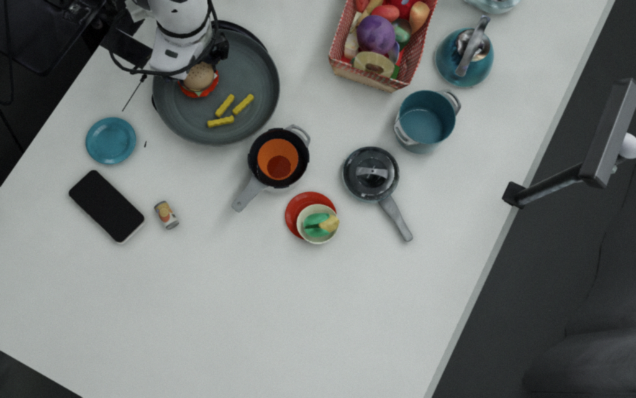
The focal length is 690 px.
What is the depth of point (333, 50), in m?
1.384
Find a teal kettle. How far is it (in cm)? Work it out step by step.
Position in the image: (461, 71)
Edge pixels: (456, 29), (484, 80)
Apparent size = √((484 − 456)² + (80 − 29)²) = 58 px
Actual size ≈ 12.0 cm
Distance from the camera = focal length × actual size / apparent size = 690 × 12.0 / 58 = 142.8 cm
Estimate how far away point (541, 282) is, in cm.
214.0
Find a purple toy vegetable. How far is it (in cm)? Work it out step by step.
Position in the image: (367, 32)
Edge pixels: (356, 30), (395, 38)
Apparent size = √((395 − 356)² + (38 − 30)²) = 40 px
Actual size ≈ 7.9 cm
Distance from the camera = focal length × actual size / apparent size = 690 × 7.9 / 40 = 136.3 cm
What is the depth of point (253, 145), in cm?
132.6
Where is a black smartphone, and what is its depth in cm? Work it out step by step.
Position in the image: (107, 216)
Edge pixels: (80, 180), (134, 233)
Apparent size = √((134 − 80)² + (233 − 180)²) = 76 px
Actual size ≈ 15.1 cm
Distance from the camera = focal length × actual size / apparent size = 690 × 15.1 / 76 = 137.1 cm
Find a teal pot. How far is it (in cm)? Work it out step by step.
Position in the image: (438, 112)
Edge pixels: (414, 153), (436, 91)
Apparent size = √((436 − 414)² + (153 − 91)²) = 66 px
Actual size ≈ 13.1 cm
Distance from the camera = focal length × actual size / apparent size = 690 × 13.1 / 66 = 137.0 cm
